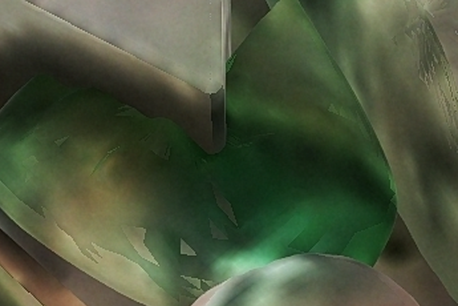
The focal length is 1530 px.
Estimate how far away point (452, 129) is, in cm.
26.6
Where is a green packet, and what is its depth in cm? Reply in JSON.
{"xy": [136, 204], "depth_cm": 26.6}
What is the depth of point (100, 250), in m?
0.269
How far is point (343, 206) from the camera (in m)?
0.262
